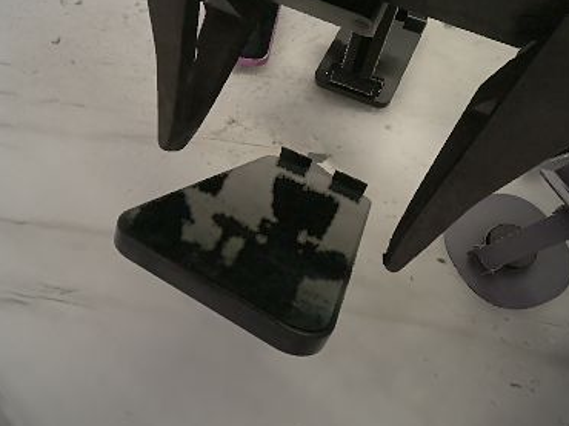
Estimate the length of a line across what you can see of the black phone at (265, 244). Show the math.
Physical size ≈ 7.0 cm
Opposite edges: (166, 194), (347, 285)
Size in pixels = sqrt((347 - 166)^2 + (285 - 194)^2) = 203 px
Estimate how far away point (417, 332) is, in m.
0.236
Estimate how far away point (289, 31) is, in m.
0.344
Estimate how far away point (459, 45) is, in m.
0.326
